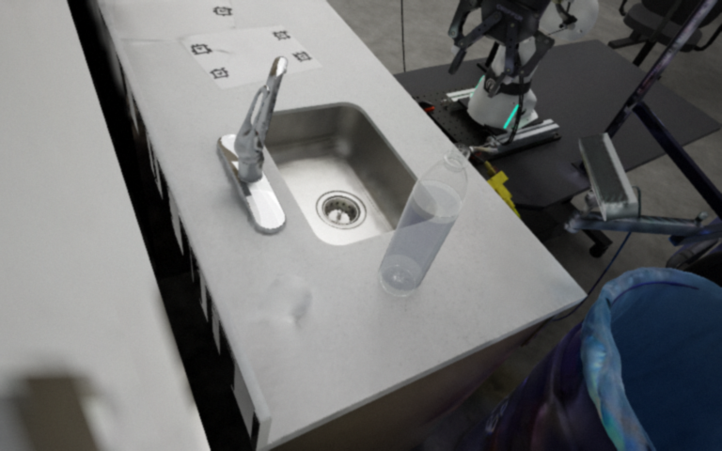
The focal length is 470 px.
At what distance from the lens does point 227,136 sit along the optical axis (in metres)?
0.922

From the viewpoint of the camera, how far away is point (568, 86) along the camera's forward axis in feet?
5.562

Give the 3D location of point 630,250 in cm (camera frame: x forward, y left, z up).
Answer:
(229.3, -131.2, -12.1)

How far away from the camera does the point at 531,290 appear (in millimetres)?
840

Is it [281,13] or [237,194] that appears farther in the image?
[281,13]

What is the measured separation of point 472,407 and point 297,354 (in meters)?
1.125

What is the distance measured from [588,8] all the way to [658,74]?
0.250 metres

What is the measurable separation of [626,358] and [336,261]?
0.819 meters

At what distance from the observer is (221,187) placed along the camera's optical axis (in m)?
0.846

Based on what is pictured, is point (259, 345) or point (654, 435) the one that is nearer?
point (259, 345)

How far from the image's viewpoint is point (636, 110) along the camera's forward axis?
118.0cm

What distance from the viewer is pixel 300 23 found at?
1294 mm

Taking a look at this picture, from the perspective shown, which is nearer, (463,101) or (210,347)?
(463,101)

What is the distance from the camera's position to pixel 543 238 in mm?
2042

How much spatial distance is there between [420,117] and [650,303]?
648 millimetres

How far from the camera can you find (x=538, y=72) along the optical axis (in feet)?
5.637

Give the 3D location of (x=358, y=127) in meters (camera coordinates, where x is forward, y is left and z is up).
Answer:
(1.149, 0.006, 0.240)
